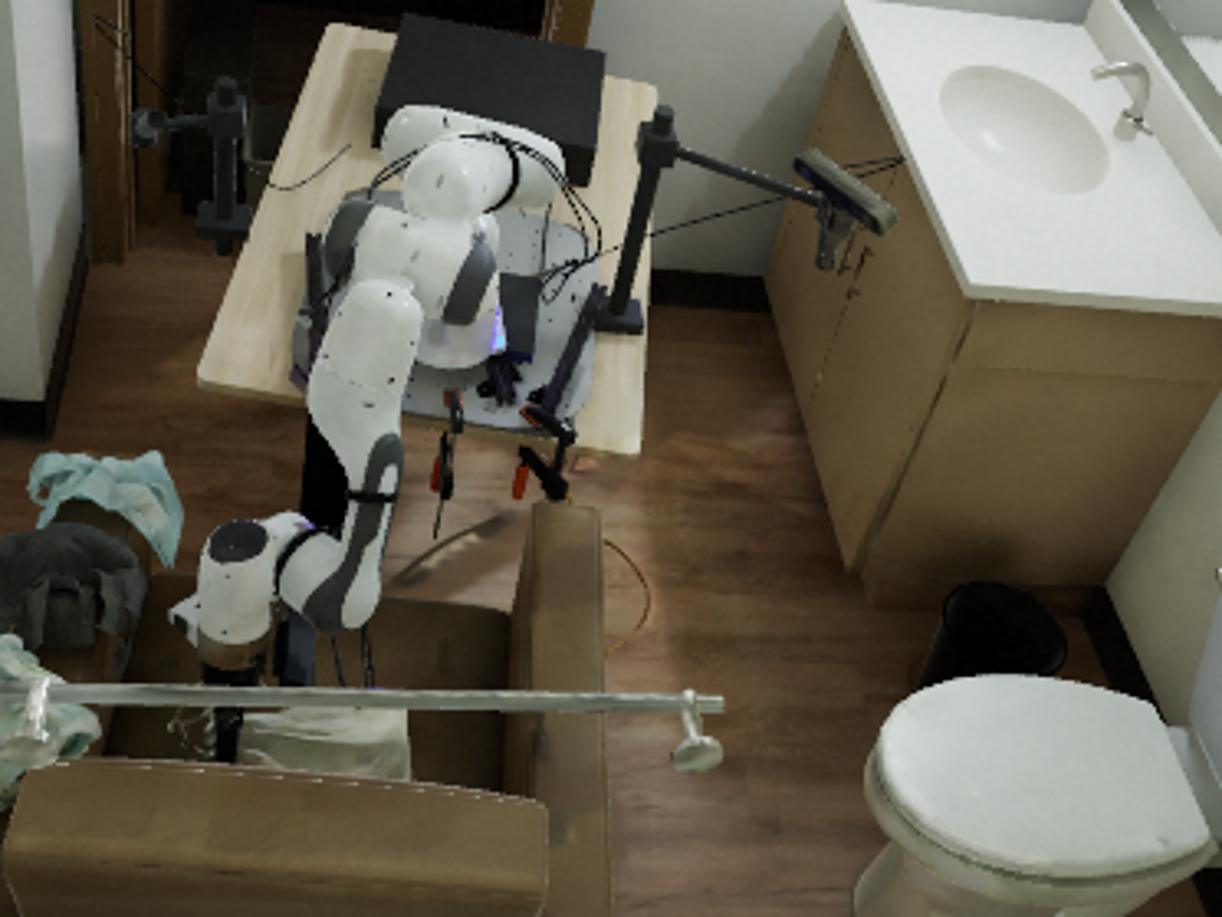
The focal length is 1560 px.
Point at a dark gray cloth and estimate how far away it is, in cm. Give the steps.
Location: (54, 606)
Edges: (41, 646), (74, 522)
Apparent size = √((74 − 41)² + (646 − 522)²) = 128 px
Real size ≈ 16.1 cm
Distance from the camera = focal length × real size ÷ apparent size = 1560 × 16.1 ÷ 128 = 196.2 cm
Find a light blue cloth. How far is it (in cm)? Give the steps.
Location: (136, 481)
Edges: (33, 470), (183, 516)
Apparent size = √((183 − 33)² + (516 − 470)²) = 157 px
Real size ≈ 21.0 cm
Distance from the camera = focal length × real size ÷ apparent size = 1560 × 21.0 ÷ 157 = 208.7 cm
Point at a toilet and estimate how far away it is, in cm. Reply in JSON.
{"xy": [1088, 780], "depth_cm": 241.9}
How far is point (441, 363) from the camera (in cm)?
234.5
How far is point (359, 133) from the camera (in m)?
2.848
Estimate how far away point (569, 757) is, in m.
1.977
